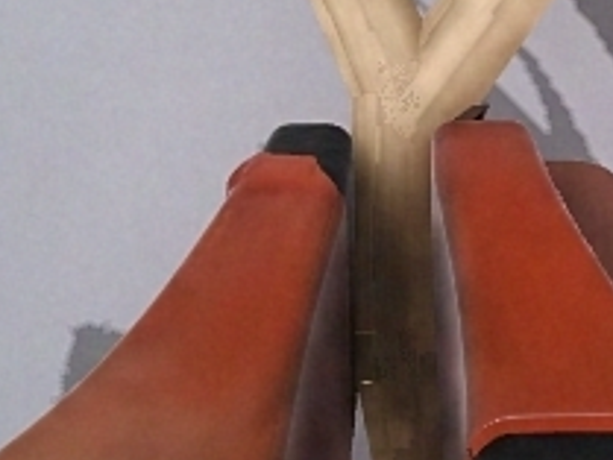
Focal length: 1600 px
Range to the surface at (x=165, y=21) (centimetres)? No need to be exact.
It's roughly 22cm from the lens.

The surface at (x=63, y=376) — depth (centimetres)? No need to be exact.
About 22cm.

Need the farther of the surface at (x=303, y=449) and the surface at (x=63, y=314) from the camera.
The surface at (x=63, y=314) is deeper.

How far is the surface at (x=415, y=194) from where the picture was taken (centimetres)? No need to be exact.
13cm, roughly.

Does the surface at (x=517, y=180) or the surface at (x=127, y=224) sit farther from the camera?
the surface at (x=127, y=224)

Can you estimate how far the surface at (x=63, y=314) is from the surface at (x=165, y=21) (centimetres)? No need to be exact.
It comes to 4cm.

